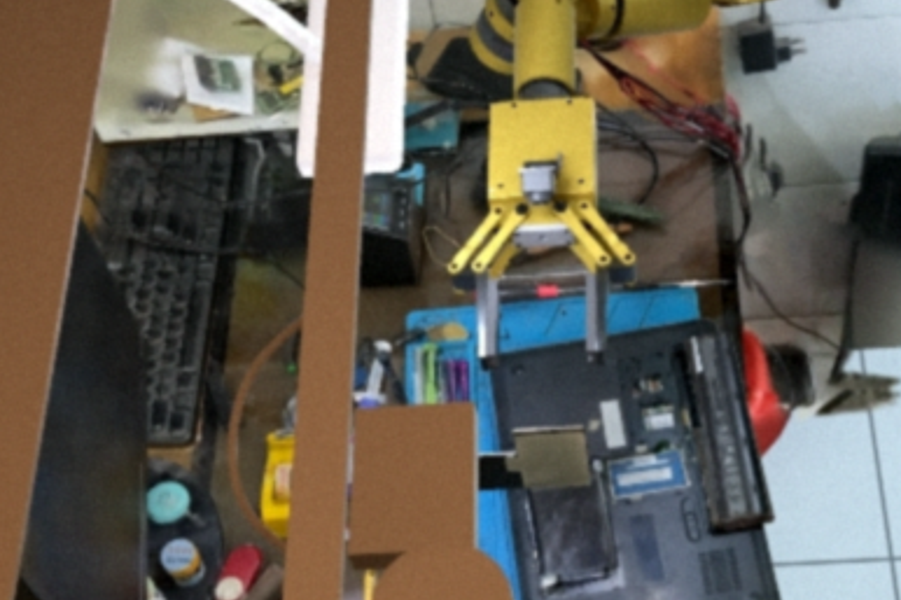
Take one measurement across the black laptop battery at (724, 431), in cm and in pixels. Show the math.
Actual size ≈ 5.7 cm
Endpoints: (693, 438), (753, 425)
Size in pixels = √((753 - 693)² + (438 - 425)²) = 61 px
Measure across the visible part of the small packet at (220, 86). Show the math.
Actual size ≈ 6.8 cm
Endpoints: (184, 85), (251, 87)
Size in pixels = √((251 - 184)² + (87 - 85)²) = 67 px
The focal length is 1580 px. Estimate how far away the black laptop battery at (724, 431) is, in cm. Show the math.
Depth = focal length · actual size / size in pixels = 1580 · 5.7 / 61 = 147.6 cm
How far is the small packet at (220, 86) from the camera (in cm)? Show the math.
Depth = focal length · actual size / size in pixels = 1580 · 6.8 / 67 = 160.4 cm
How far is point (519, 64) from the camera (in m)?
1.277
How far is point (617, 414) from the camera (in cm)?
151.3
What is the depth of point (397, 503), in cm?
65.5
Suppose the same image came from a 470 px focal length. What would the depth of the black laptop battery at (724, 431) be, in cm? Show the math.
Depth = focal length · actual size / size in pixels = 470 · 5.7 / 61 = 43.9 cm
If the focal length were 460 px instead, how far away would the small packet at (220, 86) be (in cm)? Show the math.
Depth = focal length · actual size / size in pixels = 460 · 6.8 / 67 = 46.7 cm
